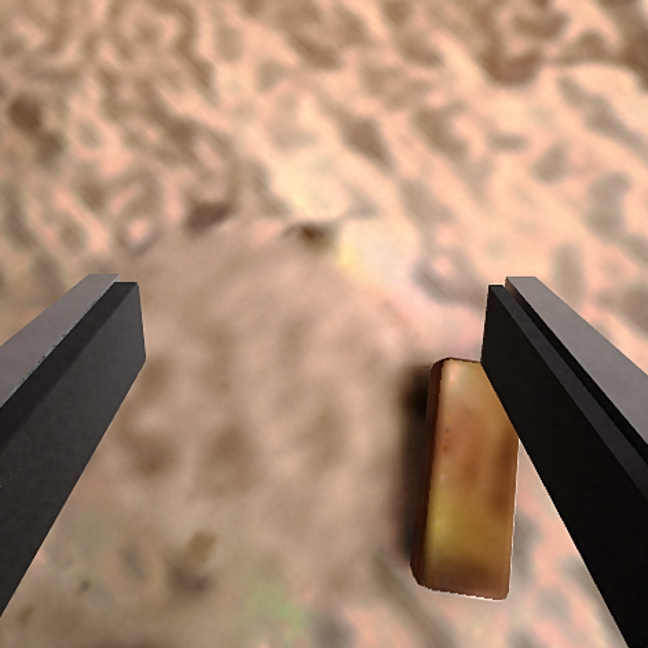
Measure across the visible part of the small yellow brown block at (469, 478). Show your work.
Real size ≈ 2.3 cm
Opposite edges: (419, 473), (517, 483)
Apparent size = √((517 − 419)² + (483 − 473)²) = 99 px
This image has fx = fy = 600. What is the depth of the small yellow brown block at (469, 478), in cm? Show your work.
Depth = focal length × real size / apparent size = 600 × 2.3 / 99 = 13.9 cm
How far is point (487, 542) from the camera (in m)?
0.136
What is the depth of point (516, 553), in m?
0.150
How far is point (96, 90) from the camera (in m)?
0.181
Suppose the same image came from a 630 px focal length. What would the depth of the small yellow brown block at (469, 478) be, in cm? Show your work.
Depth = focal length × real size / apparent size = 630 × 2.3 / 99 = 14.6 cm
